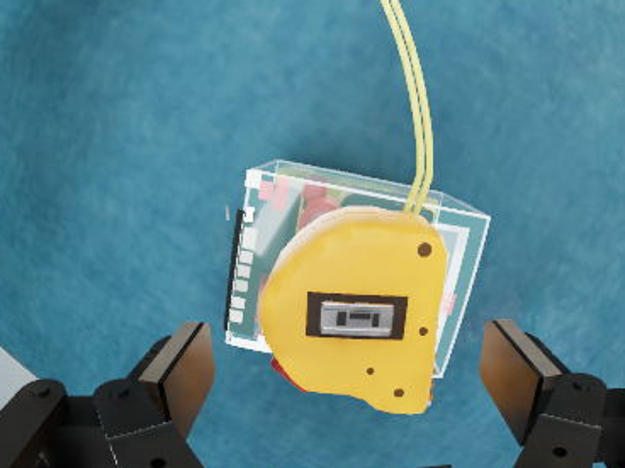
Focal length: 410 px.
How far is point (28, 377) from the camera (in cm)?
107.5
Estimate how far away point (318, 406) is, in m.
0.281
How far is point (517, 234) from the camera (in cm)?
26.3
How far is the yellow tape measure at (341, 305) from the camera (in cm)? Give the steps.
Physical span ≈ 6.1 cm
Edges: (260, 296), (438, 316)
Span in the image = sqrt((438 - 260)^2 + (316 - 296)^2) = 179 px
Distance = focal length * physical span / span in the image = 410 * 6.1 / 179 = 14.0 cm
